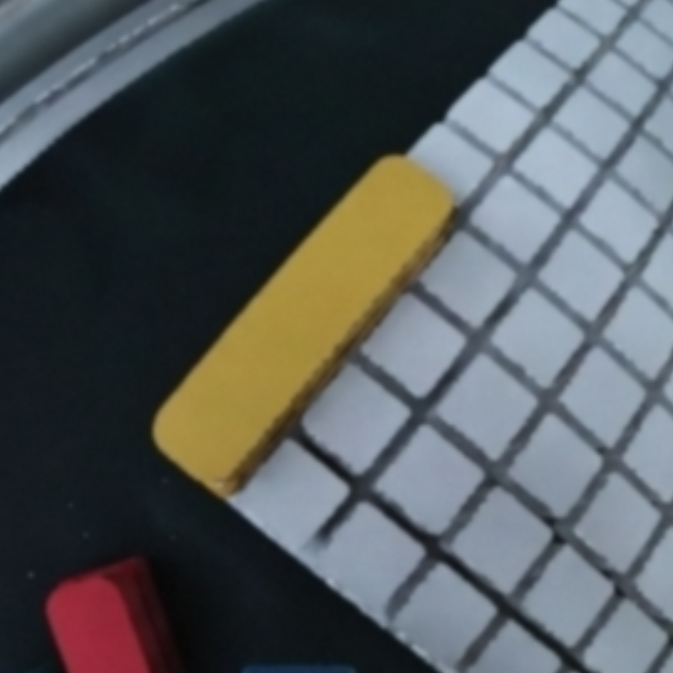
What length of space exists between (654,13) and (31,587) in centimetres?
38.7

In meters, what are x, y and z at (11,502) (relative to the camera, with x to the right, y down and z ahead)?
(-0.134, 0.064, 0.227)

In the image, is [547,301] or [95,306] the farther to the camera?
[95,306]

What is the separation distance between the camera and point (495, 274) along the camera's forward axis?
216mm

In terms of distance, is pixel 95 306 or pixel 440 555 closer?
pixel 440 555

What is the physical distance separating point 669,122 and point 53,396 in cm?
28.8

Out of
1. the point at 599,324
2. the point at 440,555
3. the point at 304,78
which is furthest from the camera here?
the point at 304,78

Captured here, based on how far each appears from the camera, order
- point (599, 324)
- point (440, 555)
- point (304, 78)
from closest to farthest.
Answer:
point (440, 555), point (599, 324), point (304, 78)

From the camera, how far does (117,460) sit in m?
0.23

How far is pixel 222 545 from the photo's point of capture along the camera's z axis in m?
0.23

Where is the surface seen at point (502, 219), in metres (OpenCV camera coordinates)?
(0.060, -0.044, 0.223)

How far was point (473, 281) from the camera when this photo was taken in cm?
21.5

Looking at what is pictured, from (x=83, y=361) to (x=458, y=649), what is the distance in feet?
0.60

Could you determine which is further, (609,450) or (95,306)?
(95,306)

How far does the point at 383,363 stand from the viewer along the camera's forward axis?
0.20 m

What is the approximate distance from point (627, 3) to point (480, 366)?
205mm

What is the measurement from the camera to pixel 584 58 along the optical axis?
0.24m

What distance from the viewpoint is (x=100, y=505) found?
0.23 m

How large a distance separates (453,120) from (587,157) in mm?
59

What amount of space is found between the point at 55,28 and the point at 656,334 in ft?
0.99

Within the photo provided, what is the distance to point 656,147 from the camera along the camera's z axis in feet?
0.80

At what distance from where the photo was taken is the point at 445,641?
0.18 m

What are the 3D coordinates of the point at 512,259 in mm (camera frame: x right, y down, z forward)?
(64, -29, 222)
